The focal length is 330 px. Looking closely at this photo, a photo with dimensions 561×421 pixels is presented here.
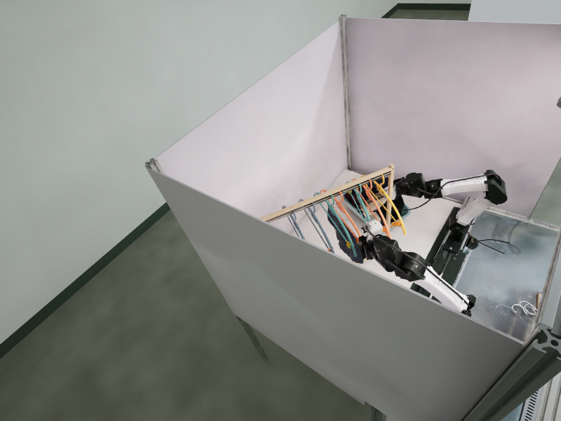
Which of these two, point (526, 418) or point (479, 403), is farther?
point (526, 418)

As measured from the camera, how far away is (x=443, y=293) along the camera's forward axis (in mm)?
1043

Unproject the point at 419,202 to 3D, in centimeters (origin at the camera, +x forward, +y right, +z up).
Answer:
(193.5, 80.7, 4.6)

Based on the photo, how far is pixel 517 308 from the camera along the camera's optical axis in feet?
4.69

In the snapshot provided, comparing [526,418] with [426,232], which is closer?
[526,418]

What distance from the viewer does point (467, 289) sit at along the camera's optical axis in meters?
1.53

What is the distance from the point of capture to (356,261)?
1.44 metres

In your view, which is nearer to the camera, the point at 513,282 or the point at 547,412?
the point at 547,412

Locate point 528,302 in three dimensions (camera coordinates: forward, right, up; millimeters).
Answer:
(1394, 1037, -386)

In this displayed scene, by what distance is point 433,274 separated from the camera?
1036 millimetres

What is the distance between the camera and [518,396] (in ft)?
1.77

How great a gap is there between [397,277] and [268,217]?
0.79 m

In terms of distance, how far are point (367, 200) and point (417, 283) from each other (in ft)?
2.89

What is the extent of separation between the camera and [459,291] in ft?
5.01

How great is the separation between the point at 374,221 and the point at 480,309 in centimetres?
75.0

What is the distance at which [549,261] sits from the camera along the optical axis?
1.55m

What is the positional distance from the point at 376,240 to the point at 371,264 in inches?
26.69
